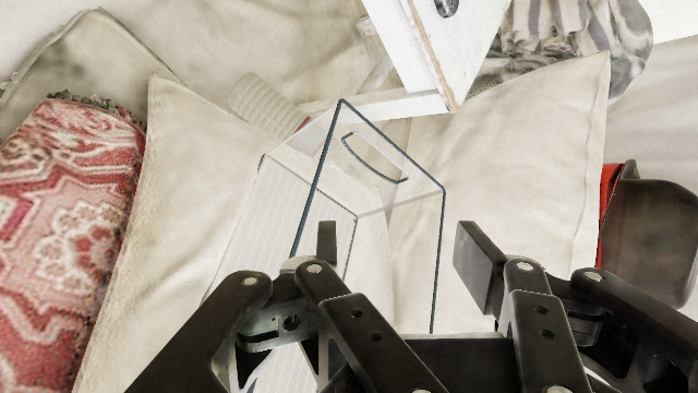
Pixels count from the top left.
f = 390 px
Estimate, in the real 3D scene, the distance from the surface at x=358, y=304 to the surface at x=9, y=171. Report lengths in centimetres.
33.3 cm.

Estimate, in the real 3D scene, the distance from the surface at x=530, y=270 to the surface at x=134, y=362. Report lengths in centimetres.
28.7 cm.

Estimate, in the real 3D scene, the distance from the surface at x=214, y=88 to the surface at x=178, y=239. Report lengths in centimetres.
26.6 cm.

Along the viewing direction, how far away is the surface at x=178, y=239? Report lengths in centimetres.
32.2 cm.

